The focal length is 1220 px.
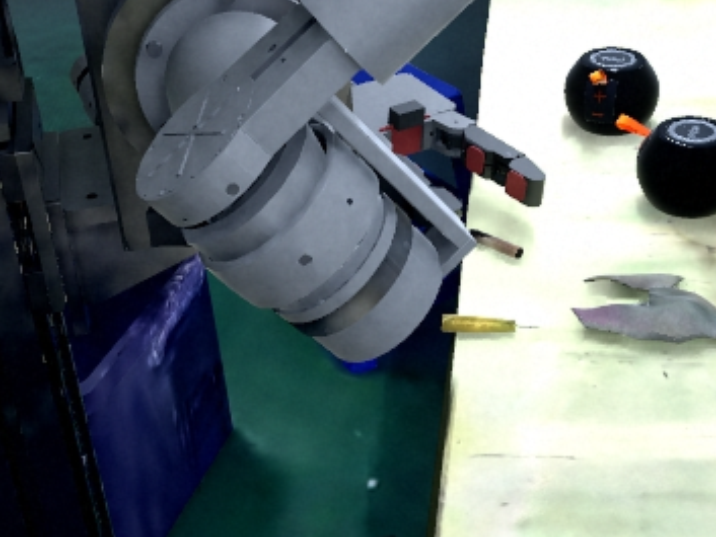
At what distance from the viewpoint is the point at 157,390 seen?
7.351ft

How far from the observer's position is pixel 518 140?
1685mm

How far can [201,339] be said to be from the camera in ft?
7.881

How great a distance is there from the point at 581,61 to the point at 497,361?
585 mm

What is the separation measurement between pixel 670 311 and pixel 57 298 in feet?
2.001

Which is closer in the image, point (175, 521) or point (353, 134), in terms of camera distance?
point (353, 134)

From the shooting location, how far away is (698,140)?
4.706ft

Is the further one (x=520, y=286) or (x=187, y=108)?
(x=520, y=286)

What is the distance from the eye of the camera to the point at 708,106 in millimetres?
1743

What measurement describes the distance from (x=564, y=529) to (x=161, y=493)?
138.4 centimetres

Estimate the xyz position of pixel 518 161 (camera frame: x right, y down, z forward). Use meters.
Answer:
(0.192, -0.129, 1.462)

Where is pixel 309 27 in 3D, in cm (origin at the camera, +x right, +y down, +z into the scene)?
(-2.4, -12.1, 61.4)

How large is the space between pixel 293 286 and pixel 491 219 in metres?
0.900

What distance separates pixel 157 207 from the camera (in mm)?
614

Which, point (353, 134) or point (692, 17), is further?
point (692, 17)

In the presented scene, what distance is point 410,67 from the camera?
9.057 feet

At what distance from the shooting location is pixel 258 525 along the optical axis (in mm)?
2341
